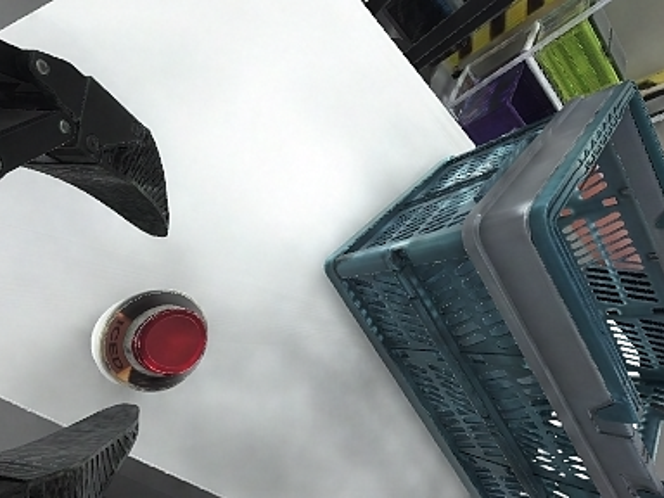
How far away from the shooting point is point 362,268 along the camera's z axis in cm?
38.9

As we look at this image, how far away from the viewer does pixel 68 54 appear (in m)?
0.33

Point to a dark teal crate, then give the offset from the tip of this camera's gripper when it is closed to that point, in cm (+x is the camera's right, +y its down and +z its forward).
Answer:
(467, 358), offset (21.5, 7.1, 17.2)

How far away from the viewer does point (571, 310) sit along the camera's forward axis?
25.6cm

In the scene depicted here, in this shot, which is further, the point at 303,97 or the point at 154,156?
the point at 303,97

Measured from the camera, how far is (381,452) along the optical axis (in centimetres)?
44.5

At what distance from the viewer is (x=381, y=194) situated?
51.1cm

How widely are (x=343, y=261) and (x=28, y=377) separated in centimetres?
27.4

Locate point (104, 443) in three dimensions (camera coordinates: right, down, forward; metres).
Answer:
(-0.079, 0.068, 0.137)

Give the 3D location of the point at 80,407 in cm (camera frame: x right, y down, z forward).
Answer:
(-19.0, 11.9, 29.6)

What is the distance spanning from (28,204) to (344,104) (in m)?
0.35

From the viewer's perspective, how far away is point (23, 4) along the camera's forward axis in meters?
0.99

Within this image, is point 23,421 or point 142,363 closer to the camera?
point 142,363

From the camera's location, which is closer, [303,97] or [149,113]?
[149,113]

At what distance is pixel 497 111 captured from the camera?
1.61 m

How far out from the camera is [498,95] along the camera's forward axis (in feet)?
5.50

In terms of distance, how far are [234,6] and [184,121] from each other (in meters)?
0.16
